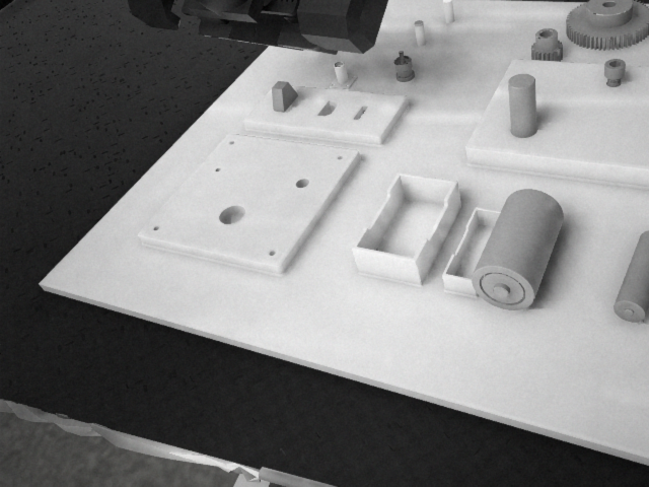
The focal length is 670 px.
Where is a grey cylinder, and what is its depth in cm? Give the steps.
Location: (522, 108)
Opposite edges: (521, 74), (524, 137)
Span in pixels = √((524 − 521)² + (137 − 74)²) = 63 px
Actual span ≈ 3.9 cm
Distance = focal length × actual span / span in pixels = 670 × 3.9 / 63 = 41.5 cm
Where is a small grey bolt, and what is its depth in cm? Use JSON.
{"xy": [615, 72], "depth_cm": 42.6}
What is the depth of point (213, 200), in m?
0.439
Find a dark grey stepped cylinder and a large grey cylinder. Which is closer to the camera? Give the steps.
Dark grey stepped cylinder: pixel (405, 70), depth ≈ 50.6 cm
Large grey cylinder: pixel (507, 279), depth ≈ 32.5 cm
Depths: 32.5 < 50.6
Closer to the camera: large grey cylinder
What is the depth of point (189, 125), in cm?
53.9
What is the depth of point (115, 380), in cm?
36.5
